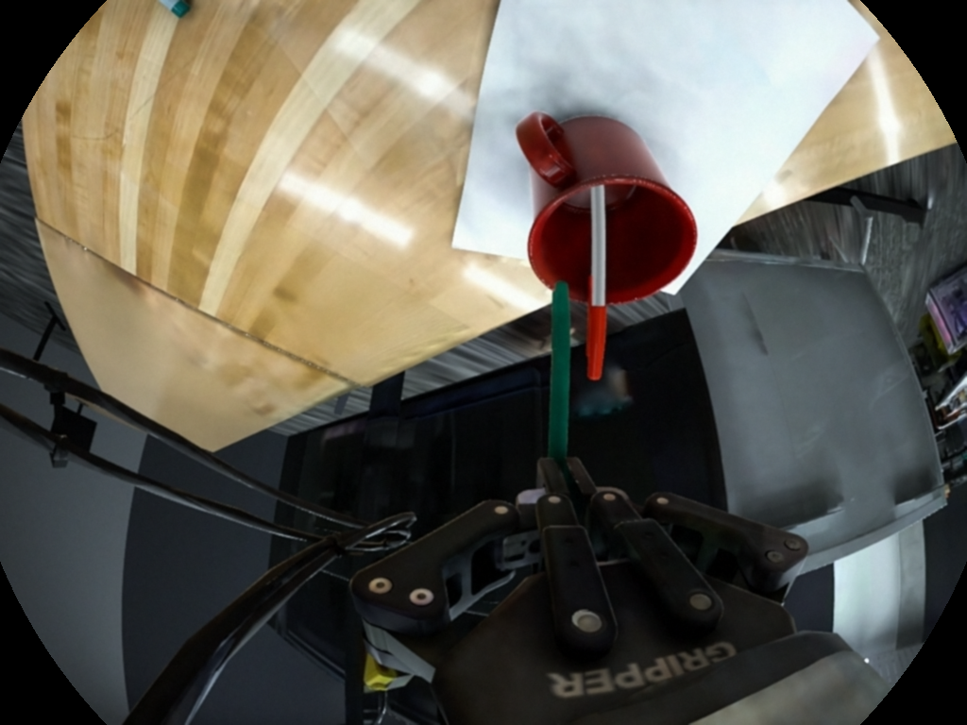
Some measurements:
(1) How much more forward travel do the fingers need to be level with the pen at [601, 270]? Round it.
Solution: Along where the gripper points, the separation between its tips and the pen at [601, 270] is 2 inches.
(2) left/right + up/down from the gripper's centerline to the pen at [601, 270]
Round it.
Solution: Relative to where the gripper currently aims, the pen at [601, 270] lies 1 inch right and 4 inches up.
